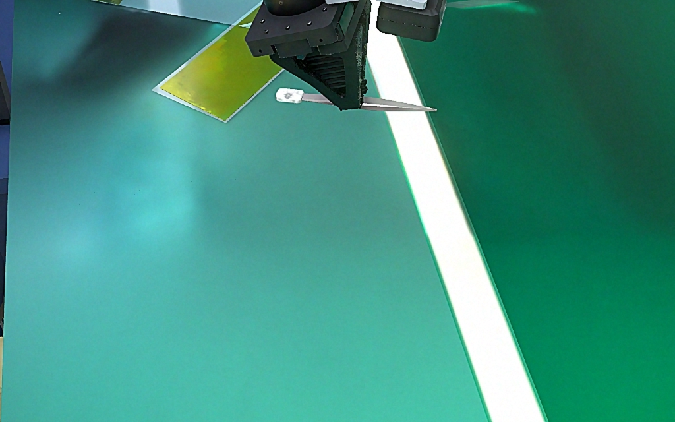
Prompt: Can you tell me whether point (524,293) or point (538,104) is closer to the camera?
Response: Point (524,293).

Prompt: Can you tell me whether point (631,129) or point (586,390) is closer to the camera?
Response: Point (586,390).

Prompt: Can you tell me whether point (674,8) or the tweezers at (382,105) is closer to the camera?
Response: The tweezers at (382,105).

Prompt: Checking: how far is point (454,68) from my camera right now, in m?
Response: About 0.935 m.

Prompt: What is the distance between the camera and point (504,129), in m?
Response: About 0.879 m.

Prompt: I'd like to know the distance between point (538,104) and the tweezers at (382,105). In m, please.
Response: About 0.192 m.

